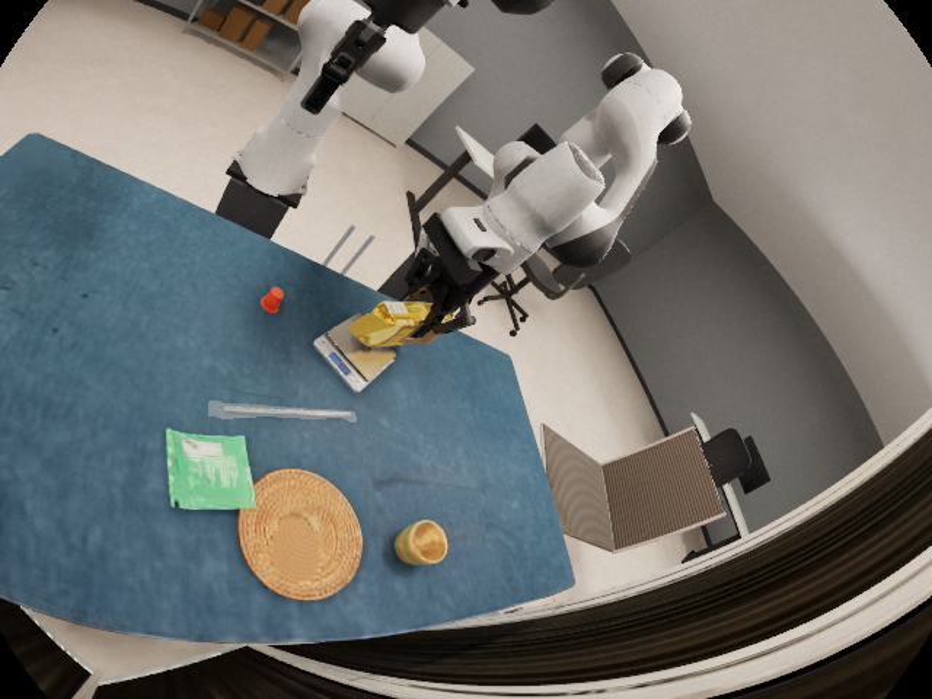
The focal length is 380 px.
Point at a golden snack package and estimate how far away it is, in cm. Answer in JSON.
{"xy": [396, 319], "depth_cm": 50.4}
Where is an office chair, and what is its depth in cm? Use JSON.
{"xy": [651, 497], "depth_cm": 142.6}
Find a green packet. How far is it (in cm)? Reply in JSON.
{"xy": [211, 472], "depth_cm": 31.9}
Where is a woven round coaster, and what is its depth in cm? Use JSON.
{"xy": [318, 542], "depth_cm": 36.5}
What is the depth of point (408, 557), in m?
0.417
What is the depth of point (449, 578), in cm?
46.5
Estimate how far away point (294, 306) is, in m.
0.546
